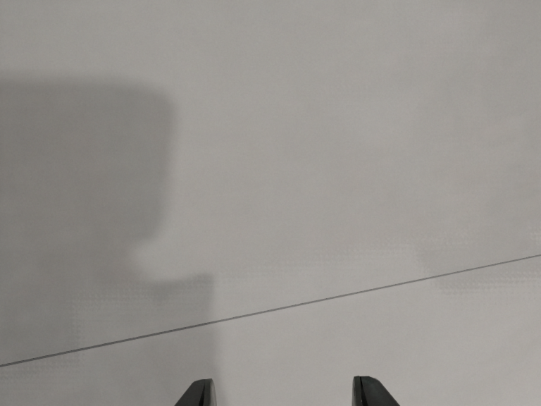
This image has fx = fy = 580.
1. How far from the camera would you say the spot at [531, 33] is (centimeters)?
19.6 centimeters
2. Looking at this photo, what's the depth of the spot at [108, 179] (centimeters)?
16.4 centimeters
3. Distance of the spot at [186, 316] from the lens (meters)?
0.217 meters
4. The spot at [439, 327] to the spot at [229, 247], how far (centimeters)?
15.8 centimeters
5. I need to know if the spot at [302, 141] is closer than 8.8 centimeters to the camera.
No
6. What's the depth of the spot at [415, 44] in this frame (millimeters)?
178 millimeters
